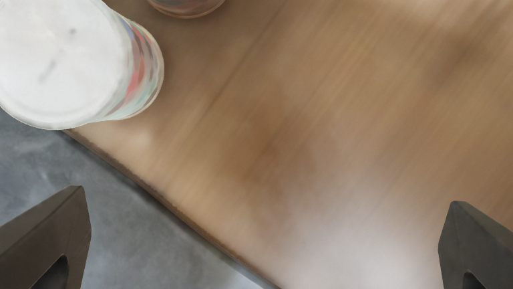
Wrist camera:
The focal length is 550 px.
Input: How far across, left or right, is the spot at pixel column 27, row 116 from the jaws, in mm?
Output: 102 millimeters left
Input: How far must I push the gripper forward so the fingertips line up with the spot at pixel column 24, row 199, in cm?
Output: 15.9 centimeters
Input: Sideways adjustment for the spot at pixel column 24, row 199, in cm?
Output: 14.4 centimeters left
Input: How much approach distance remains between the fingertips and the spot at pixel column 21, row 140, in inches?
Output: 7.0 inches
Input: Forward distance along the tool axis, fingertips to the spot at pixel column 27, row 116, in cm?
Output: 10.9 centimeters
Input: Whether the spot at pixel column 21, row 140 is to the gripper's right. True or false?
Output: false
